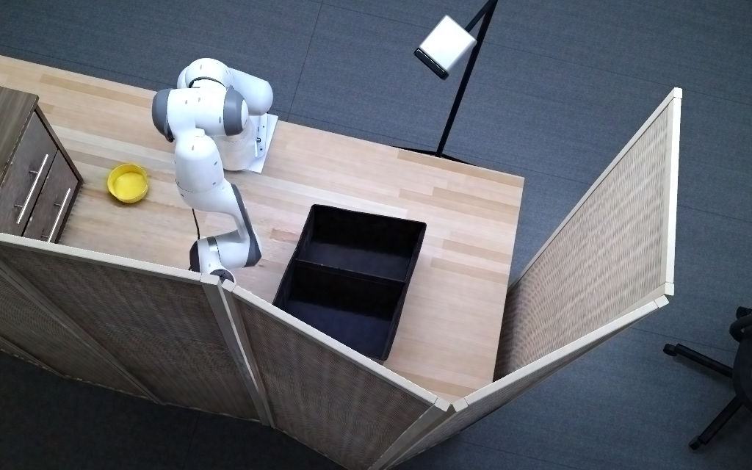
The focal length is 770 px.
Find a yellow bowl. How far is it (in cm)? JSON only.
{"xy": [131, 181], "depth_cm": 234.7}
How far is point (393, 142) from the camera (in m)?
3.355
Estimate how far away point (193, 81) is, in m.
1.788
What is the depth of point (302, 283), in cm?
227.7
